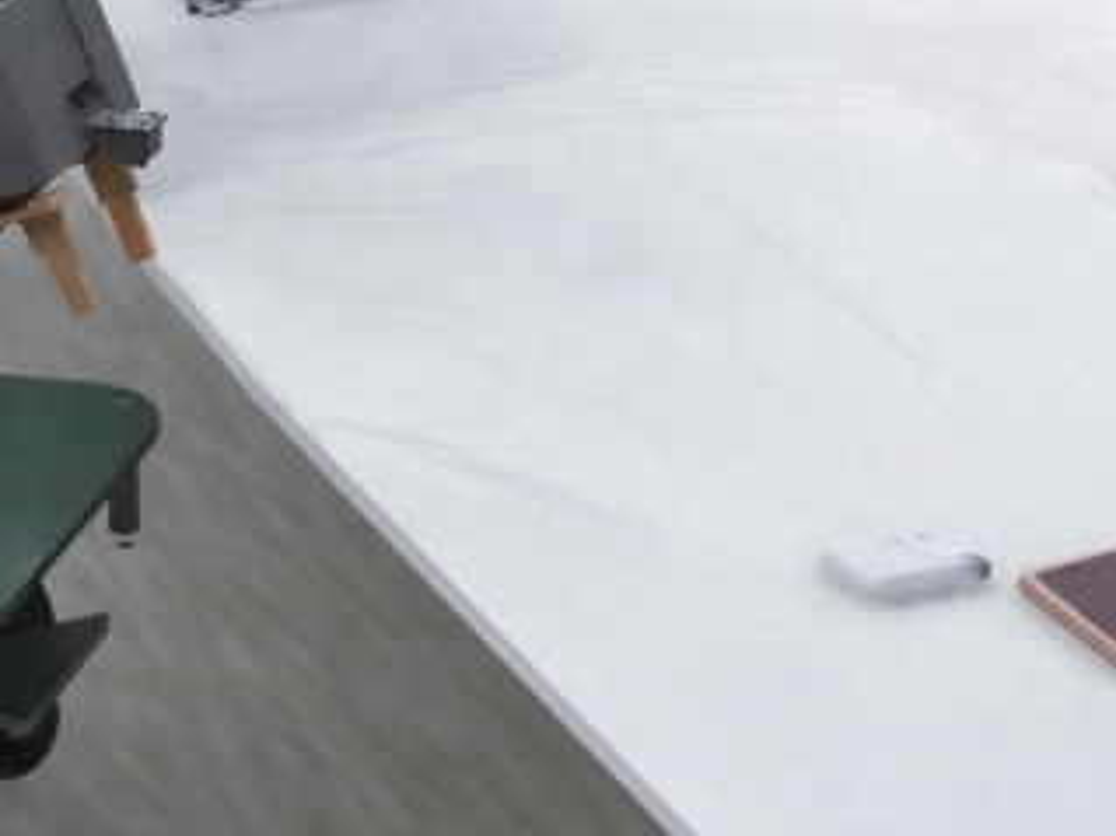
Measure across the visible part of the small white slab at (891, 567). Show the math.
Actual span ≈ 7.9 cm
Opposite edges: (829, 573), (986, 559)
Span in the image = sqrt((986 - 829)^2 + (573 - 559)^2) = 158 px
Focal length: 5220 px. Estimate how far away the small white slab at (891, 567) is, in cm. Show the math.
Depth = focal length * actual span / span in the image = 5220 * 7.9 / 158 = 261.0 cm
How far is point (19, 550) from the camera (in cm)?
315.8
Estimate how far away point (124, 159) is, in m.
2.623
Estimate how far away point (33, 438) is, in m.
3.331
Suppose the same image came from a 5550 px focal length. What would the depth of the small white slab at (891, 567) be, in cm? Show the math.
Depth = focal length * actual span / span in the image = 5550 * 7.9 / 158 = 277.5 cm
